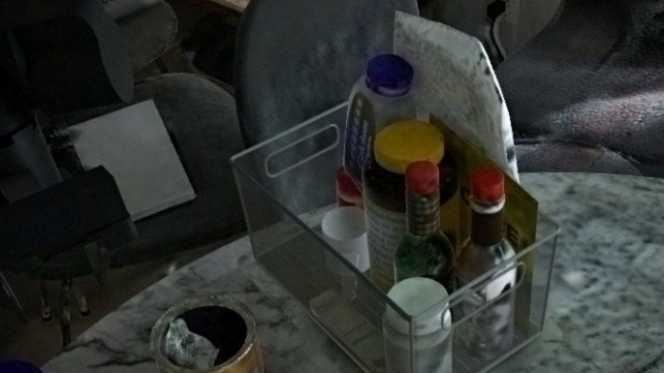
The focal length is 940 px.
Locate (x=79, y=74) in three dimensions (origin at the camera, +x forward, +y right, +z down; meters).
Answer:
(0.548, -0.146, -0.065)

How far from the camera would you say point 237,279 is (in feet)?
2.894

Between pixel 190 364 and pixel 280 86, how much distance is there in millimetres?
533

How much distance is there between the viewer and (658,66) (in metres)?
1.628

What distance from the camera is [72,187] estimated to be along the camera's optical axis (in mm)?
539

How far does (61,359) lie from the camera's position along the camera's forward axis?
0.823m

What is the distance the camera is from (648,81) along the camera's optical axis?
5.198ft

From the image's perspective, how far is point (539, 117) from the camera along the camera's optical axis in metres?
1.524

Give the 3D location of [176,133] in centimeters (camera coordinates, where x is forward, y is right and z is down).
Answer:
(159.1, -26.1, -9.0)

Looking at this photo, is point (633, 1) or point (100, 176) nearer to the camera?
point (100, 176)

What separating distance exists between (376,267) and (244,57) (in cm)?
43.1

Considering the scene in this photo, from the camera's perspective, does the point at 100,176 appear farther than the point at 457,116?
No

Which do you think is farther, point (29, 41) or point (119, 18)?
point (119, 18)

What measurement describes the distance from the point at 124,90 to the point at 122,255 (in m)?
0.803

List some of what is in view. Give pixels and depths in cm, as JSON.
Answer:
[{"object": "clear box", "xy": [383, 327], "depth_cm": 70.3}]

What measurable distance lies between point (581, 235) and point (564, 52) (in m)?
0.868

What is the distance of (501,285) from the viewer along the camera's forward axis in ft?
2.352

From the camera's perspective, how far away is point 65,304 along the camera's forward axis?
1.409 metres
